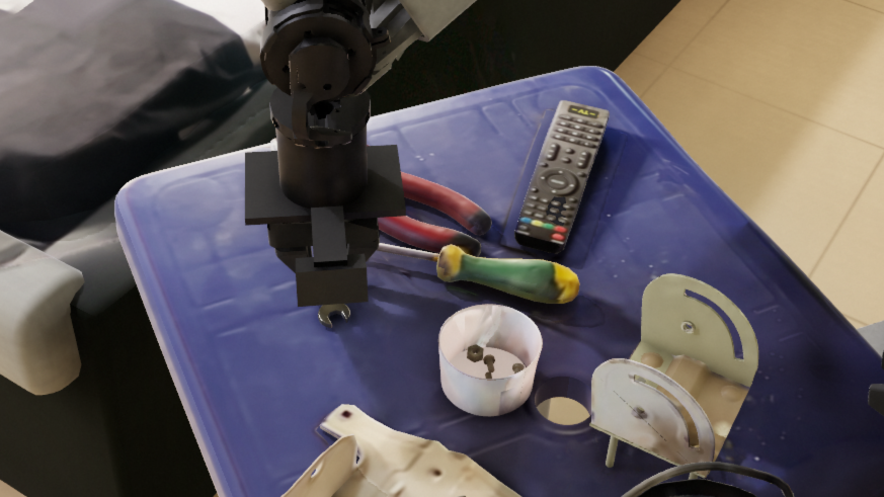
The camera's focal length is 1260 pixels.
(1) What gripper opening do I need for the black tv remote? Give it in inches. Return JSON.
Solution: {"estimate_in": 1.7}
